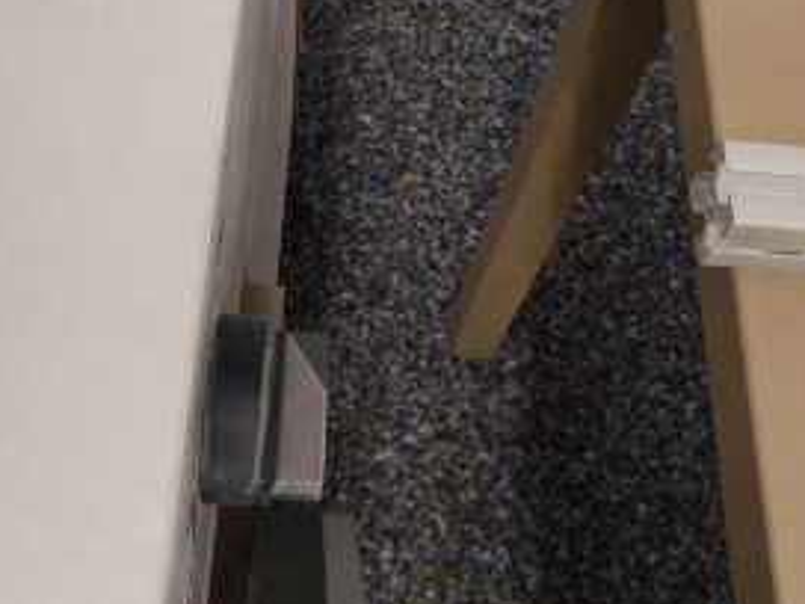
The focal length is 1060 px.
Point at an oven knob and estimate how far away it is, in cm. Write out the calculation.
Location: (288, 439)
Edge pixels: (260, 496), (269, 320)
Span in the image = sqrt((269 - 260)^2 + (496 - 320)^2) = 176 px
Real span: about 3.1 cm
Distance = focal length * real span / span in the image = 1060 * 3.1 / 176 = 18.7 cm
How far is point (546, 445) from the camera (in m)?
0.711
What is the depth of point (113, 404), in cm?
15.5
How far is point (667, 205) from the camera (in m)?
0.812
